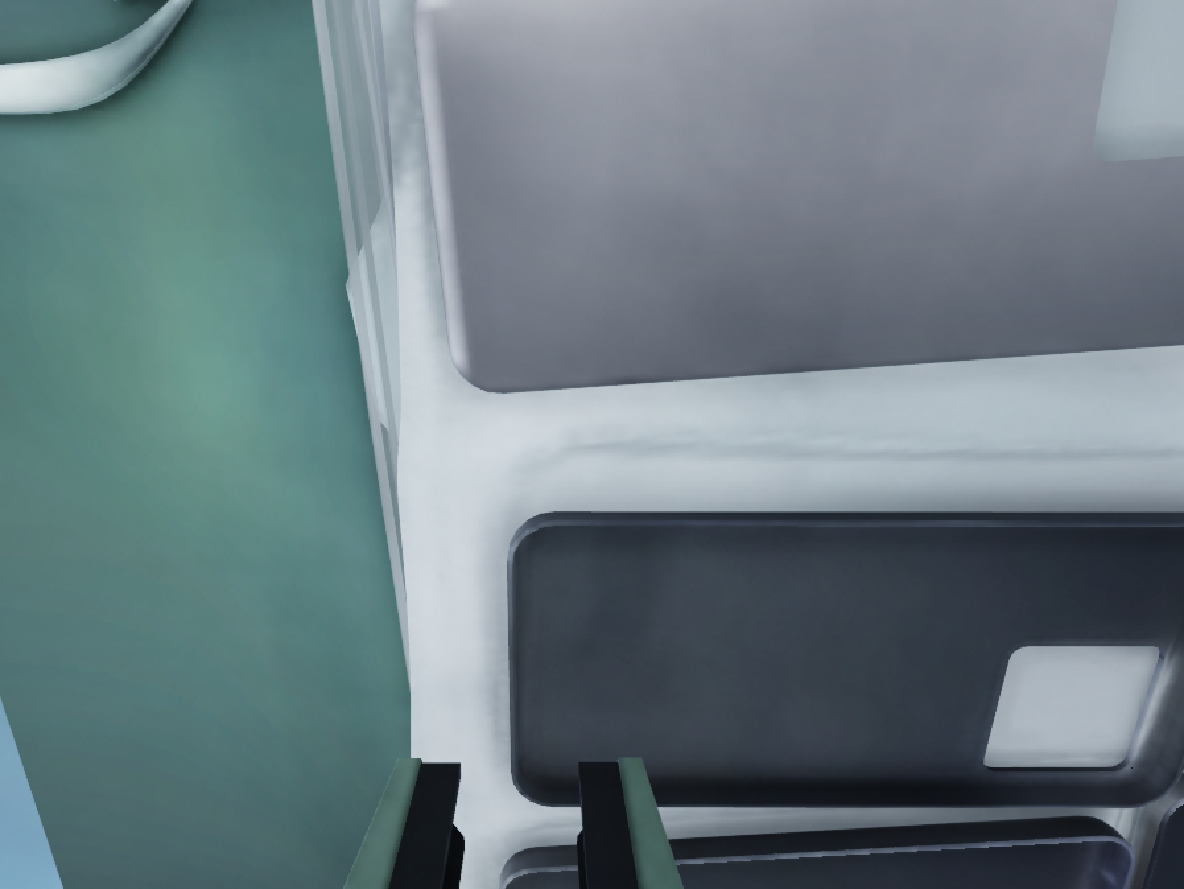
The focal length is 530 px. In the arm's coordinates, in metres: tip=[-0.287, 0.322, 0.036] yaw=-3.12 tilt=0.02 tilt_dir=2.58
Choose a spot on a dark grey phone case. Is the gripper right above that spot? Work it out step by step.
Dark grey phone case: at (767, 702)
Where the gripper would land: (523, 687)
Offset right in the picture ≈ 0.062 m
Offset up in the picture ≈ -0.005 m
Picture right, in the arm's axes = (cos(yaw), sin(yaw)) = (cos(-3.12), sin(-3.12)) = (-1.000, -0.022)
Picture up, in the arm's axes = (-sin(yaw), cos(yaw)) = (0.022, -1.000)
Move = offset right × picture right + offset up × picture up = 0.062 × (-1.000, -0.022) + (-0.005) × (0.022, -1.000) = (-0.062, 0.004) m
Goal = tip + move = (-0.287, 0.322) + (-0.062, 0.004) = (-0.349, 0.326) m
Length of the move = √((-0.062)² + 0.004²) = 0.062 m
Lined up (within 0.02 m)? 0.062 ≥ 0.02, so no
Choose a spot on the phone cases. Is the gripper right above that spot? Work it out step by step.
Phone cases: at (887, 124)
Where the gripper would land: (523, 687)
Offset right in the picture ≈ 0.070 m
Offset up in the picture ≈ 0.127 m
Picture right, in the arm's axes = (cos(yaw), sin(yaw)) = (cos(-3.12), sin(-3.12)) = (-1.000, -0.022)
Picture up, in the arm's axes = (-sin(yaw), cos(yaw)) = (0.022, -1.000)
Move = offset right × picture right + offset up × picture up = 0.070 × (-1.000, -0.022) + 0.127 × (0.022, -1.000) = (-0.067, -0.129) m
Goal = tip + move = (-0.287, 0.322) + (-0.067, -0.129) = (-0.354, 0.193) m
Length of the move = √((-0.067)² + (-0.129)²) = 0.145 m
Lined up (within 0.02 m)? 0.145 ≥ 0.02, so no
